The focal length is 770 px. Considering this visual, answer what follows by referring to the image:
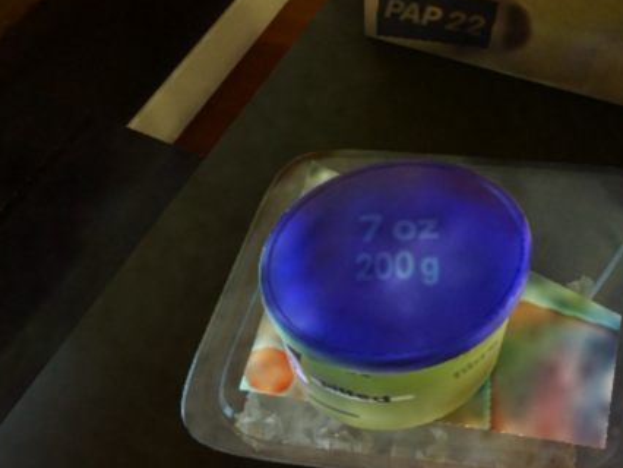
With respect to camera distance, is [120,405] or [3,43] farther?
[3,43]

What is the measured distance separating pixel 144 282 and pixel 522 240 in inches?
8.73

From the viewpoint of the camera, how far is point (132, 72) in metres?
1.302

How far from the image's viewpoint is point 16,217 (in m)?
0.839

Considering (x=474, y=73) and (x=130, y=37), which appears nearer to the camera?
(x=474, y=73)

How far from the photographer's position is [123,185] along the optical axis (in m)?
0.852

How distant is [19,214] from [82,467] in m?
0.546

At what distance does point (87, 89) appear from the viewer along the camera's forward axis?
1.214m

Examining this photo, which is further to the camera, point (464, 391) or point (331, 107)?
point (331, 107)

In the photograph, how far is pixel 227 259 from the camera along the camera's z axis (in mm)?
413

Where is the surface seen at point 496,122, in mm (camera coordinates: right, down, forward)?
(109, -66, 454)

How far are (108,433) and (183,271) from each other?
0.093 m

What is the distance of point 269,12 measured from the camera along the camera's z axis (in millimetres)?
1628

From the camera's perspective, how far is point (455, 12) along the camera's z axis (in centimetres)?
45.1

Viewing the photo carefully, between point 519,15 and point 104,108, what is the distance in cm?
96.1

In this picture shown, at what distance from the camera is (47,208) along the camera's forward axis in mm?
842

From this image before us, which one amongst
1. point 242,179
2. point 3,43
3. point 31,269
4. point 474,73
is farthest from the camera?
point 3,43

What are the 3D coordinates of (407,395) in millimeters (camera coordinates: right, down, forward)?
(33, 56, 263)

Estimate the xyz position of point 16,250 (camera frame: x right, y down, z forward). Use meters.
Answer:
(-0.312, 0.018, 0.813)

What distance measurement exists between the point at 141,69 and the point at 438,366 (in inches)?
45.98

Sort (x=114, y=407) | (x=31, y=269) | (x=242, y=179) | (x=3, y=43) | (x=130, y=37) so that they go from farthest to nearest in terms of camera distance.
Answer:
(x=130, y=37) → (x=3, y=43) → (x=31, y=269) → (x=242, y=179) → (x=114, y=407)

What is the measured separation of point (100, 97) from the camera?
1250 millimetres

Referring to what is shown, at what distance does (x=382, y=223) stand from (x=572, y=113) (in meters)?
0.237
